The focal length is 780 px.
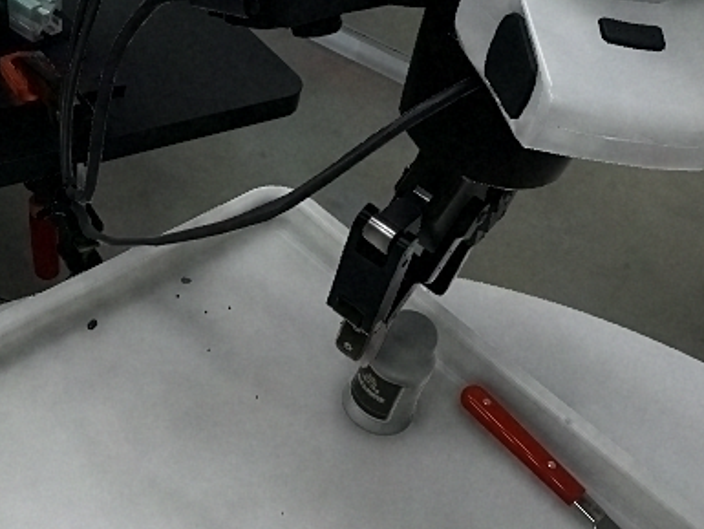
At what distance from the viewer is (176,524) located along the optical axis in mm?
378

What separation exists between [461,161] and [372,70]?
1.95 meters

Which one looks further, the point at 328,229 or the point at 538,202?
the point at 538,202

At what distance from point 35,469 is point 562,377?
0.33 meters

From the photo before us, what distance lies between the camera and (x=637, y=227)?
6.441 ft

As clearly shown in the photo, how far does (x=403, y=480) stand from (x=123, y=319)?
7.34 inches

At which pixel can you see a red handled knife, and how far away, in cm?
(587,506), 44.0 cm

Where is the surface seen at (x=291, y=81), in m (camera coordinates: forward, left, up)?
(0.577, 0.045, 0.134)

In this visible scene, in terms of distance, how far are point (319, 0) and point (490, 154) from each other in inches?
3.34

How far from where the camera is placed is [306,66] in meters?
2.13

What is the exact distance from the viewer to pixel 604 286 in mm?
1773

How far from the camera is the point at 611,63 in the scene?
0.23m

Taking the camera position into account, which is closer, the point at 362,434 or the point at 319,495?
the point at 319,495

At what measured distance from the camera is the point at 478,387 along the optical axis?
0.47 metres

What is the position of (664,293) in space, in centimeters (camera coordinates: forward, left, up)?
(180.7, -69.0, -6.6)

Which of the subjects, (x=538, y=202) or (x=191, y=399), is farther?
(x=538, y=202)

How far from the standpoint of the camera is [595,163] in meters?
2.13

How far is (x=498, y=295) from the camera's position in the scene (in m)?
0.56
